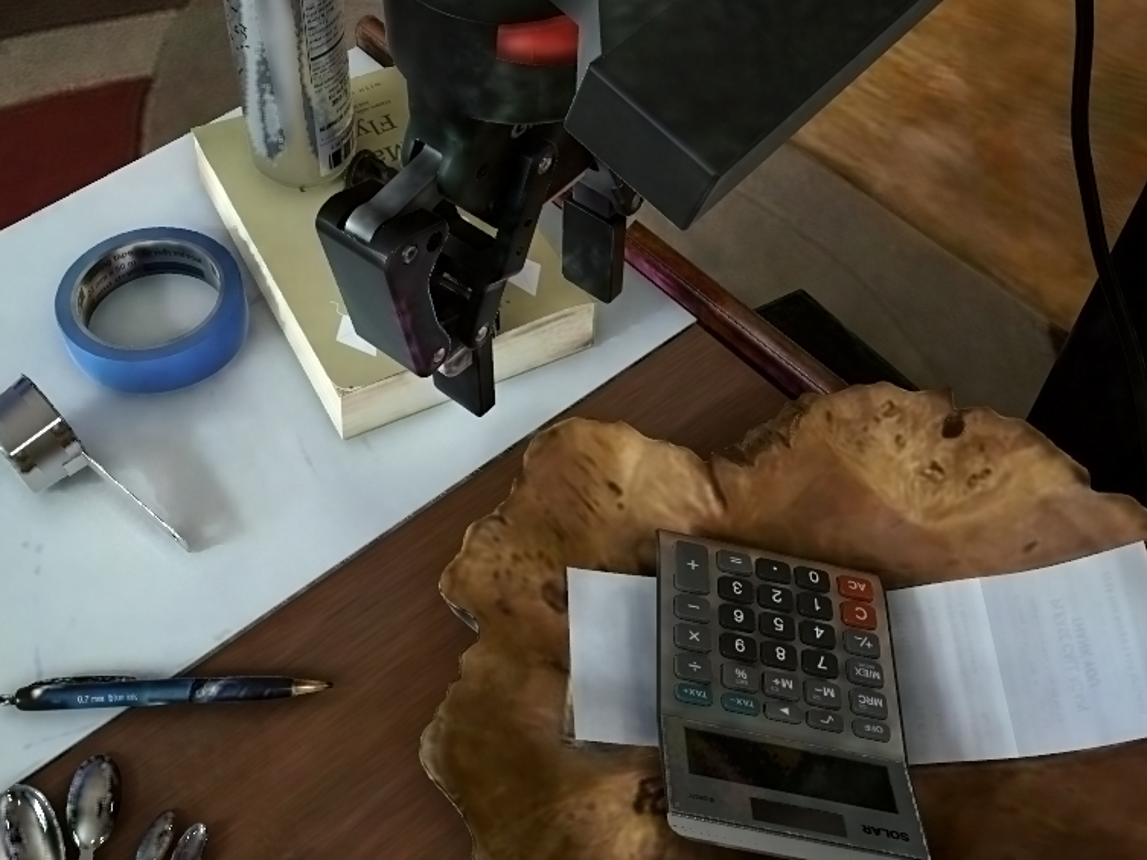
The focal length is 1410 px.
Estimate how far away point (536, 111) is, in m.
0.349
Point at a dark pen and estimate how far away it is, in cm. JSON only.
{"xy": [258, 687], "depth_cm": 59.6}
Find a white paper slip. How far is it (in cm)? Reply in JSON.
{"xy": [1044, 694], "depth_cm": 56.7}
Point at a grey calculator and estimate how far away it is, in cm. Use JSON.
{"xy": [806, 640], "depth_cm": 56.9}
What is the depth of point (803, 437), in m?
0.620
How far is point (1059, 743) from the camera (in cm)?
55.6
